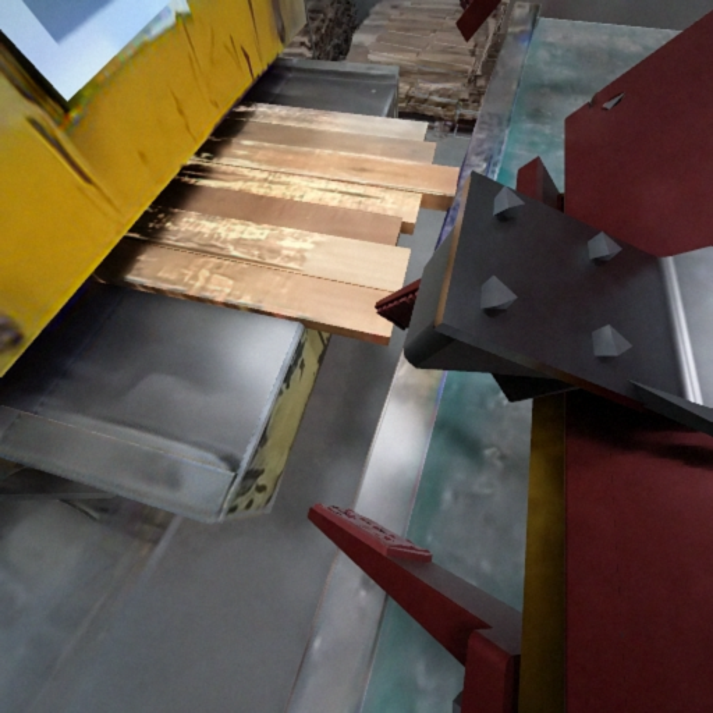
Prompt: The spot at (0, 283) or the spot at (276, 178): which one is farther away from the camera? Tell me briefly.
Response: The spot at (276, 178) is further.

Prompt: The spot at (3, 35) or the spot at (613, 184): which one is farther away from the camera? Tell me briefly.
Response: The spot at (3, 35) is further.

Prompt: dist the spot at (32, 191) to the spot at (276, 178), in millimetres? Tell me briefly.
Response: approx 214mm

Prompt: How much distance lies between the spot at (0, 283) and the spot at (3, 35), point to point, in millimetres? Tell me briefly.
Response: approx 145mm

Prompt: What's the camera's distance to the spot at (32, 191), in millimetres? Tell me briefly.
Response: The spot at (32, 191) sits about 185mm away.

